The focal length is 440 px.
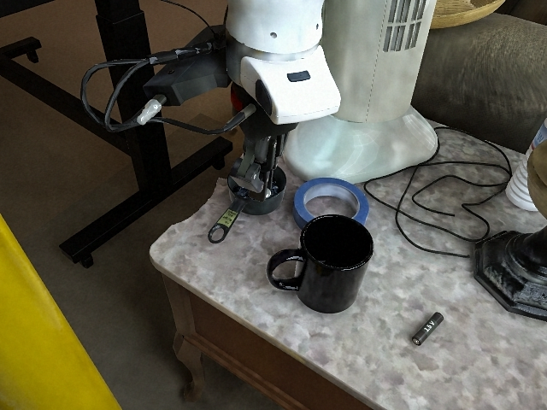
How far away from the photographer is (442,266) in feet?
1.939

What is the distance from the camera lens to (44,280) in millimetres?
1194

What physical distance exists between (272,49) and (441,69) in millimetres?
507

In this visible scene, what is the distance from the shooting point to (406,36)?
23.11 inches

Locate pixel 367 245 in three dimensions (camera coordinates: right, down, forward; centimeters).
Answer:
(10.7, 4.6, 50.1)

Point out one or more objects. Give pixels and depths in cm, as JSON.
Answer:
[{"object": "black cord", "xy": [467, 239], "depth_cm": 61.9}, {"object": "small battery", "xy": [436, 320], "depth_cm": 52.1}, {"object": "black mug", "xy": [326, 246], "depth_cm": 55.9}, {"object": "blue tape roll", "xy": [303, 197], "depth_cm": 63.6}, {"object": "dark measuring cup", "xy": [267, 208], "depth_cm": 62.8}]

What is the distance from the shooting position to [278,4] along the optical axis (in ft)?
1.134

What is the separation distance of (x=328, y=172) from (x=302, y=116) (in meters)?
0.311

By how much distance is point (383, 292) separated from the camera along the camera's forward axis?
560mm

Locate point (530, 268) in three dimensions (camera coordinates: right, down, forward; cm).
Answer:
(31.2, 7.7, 53.7)

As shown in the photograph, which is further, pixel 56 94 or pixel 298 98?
pixel 56 94

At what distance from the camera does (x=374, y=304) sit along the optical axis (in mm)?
547

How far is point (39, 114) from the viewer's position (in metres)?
1.707

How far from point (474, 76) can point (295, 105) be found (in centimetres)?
51.8

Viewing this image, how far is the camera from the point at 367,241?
504 mm

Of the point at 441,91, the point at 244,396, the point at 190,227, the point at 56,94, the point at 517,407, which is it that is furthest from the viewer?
the point at 56,94

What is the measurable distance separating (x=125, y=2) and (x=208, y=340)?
2.271 ft

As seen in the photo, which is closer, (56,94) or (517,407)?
(517,407)
